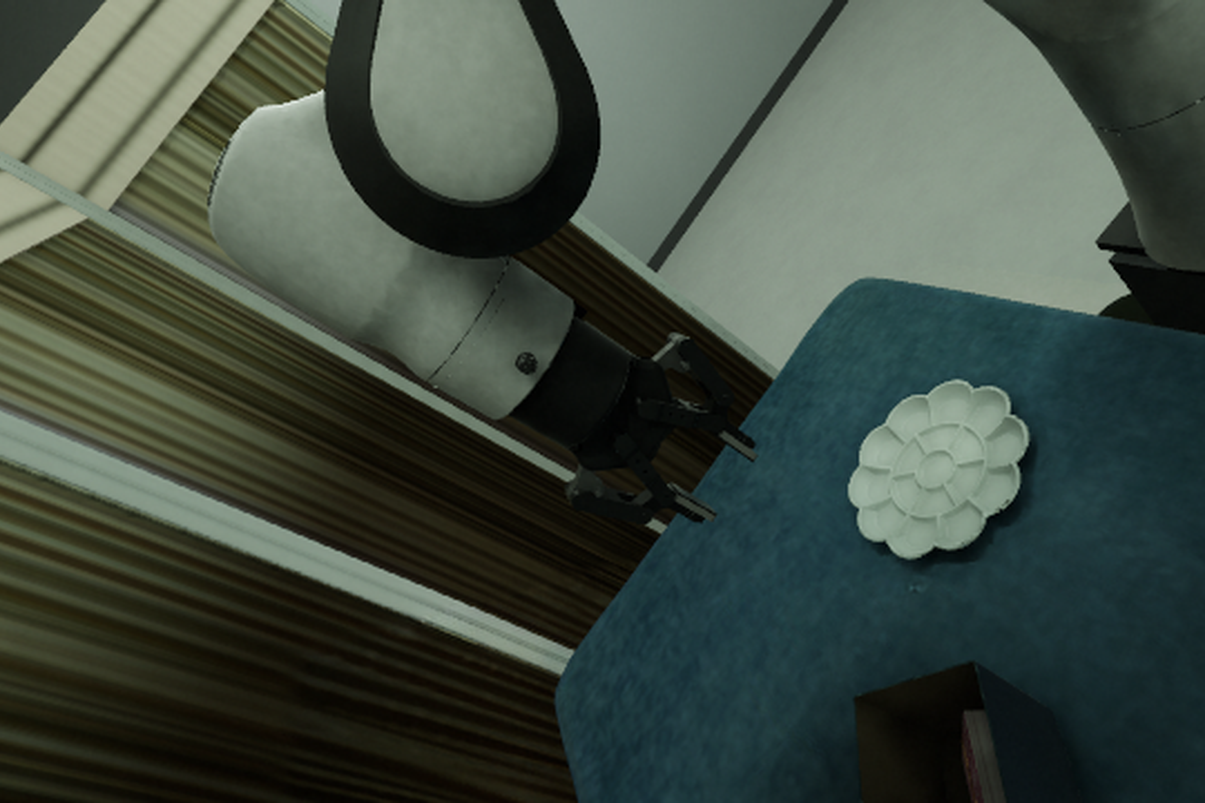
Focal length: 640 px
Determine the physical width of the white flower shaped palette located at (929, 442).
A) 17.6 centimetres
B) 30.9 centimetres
A) 17.6 centimetres
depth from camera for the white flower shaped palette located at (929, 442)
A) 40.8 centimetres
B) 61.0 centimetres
B) 61.0 centimetres
